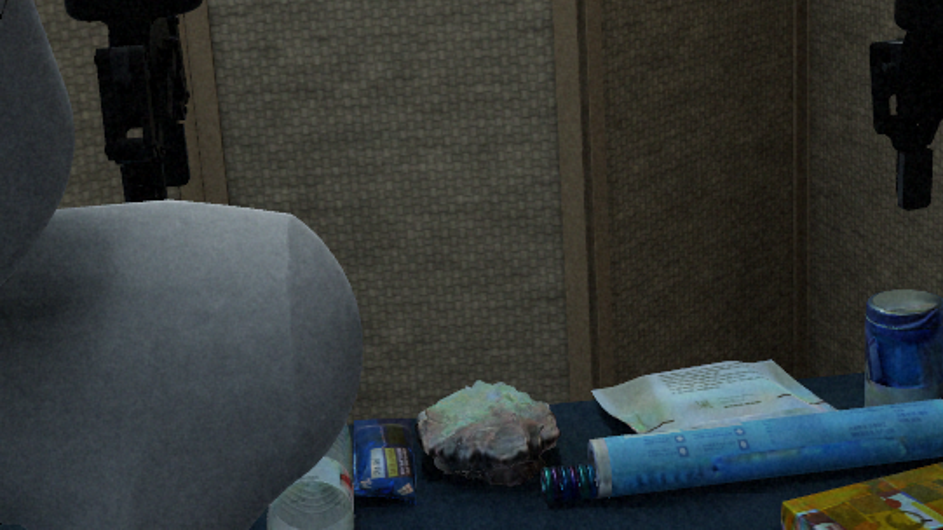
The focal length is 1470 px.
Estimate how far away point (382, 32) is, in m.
1.740
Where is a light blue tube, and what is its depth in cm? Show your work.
Location: (699, 448)
Endpoints: (770, 418), (777, 477)
Span in the image = √((777 - 770)² + (477 - 418)²) = 59 px
Physical span ≈ 4.7 cm
Depth = focal length · physical span / span in the image = 1470 · 4.7 / 59 = 117.1 cm
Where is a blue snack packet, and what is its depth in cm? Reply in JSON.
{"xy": [377, 475], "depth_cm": 119.2}
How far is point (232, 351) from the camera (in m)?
0.484
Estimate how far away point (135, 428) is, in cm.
48.0
